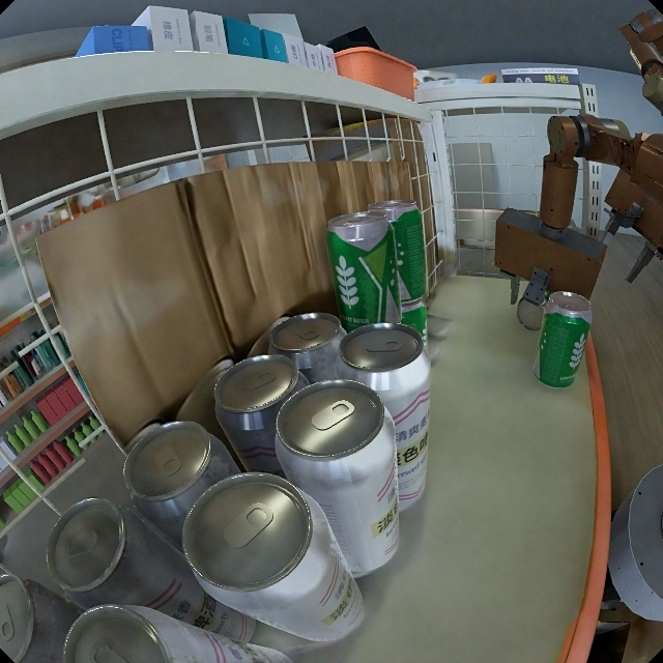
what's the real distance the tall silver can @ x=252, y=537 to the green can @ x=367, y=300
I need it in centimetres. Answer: 21.3
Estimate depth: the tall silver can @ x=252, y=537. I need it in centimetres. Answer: 9.8
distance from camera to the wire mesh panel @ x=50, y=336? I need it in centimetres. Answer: 12.2
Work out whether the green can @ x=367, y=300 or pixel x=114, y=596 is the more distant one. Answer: green can @ x=367, y=300
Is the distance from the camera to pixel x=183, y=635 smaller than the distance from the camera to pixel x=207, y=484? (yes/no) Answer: Yes
